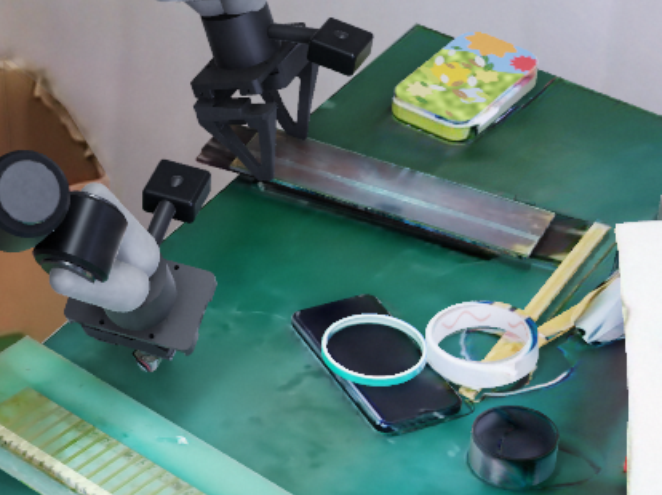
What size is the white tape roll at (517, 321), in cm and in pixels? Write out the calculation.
Physical size ≈ 8.7 cm
Edge pixels: (427, 344), (538, 344)
Size in the image = 538 - 427 = 111 px
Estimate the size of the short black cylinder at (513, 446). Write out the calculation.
Physical size ≈ 6.5 cm
Edge pixels: (470, 440), (556, 452)
Size in the image = √((556 - 470)² + (452 - 440)²) = 87 px
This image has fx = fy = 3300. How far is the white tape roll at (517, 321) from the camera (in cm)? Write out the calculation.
Depth = focal length × physical size / size in the image = 3300 × 8.7 / 111 = 258.6 cm
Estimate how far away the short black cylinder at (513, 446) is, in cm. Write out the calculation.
Depth = focal length × physical size / size in the image = 3300 × 6.5 / 87 = 246.6 cm
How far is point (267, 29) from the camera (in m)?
2.703
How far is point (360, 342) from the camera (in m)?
2.589
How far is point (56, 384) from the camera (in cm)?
253.9
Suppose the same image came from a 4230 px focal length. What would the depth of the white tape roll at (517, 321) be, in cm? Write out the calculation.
Depth = focal length × physical size / size in the image = 4230 × 8.7 / 111 = 331.5 cm
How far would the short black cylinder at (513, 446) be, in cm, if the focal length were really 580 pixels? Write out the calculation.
Depth = focal length × physical size / size in the image = 580 × 6.5 / 87 = 43.3 cm
